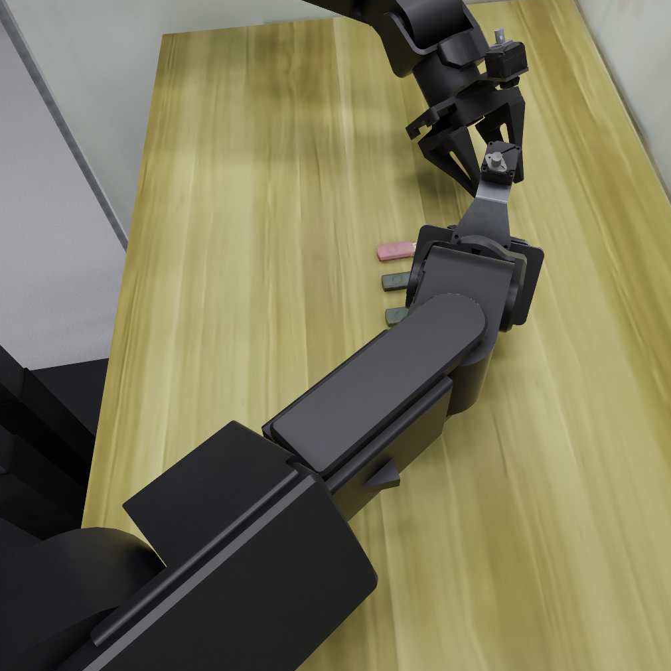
Depth-wise, the pink usb drive at (394, 253) or point (377, 420): which comes first?
A. point (377, 420)
B. the pink usb drive at (394, 253)
A
For point (249, 512) and point (663, 255), whose distance to the camera is larger?
A. point (663, 255)
B. point (249, 512)
A
Has point (525, 656) got more than 200 millimeters of space between it and the camera?
A. Yes
B. No
A
farther from camera: point (525, 69) than point (198, 249)?
A. No
B. Yes
A
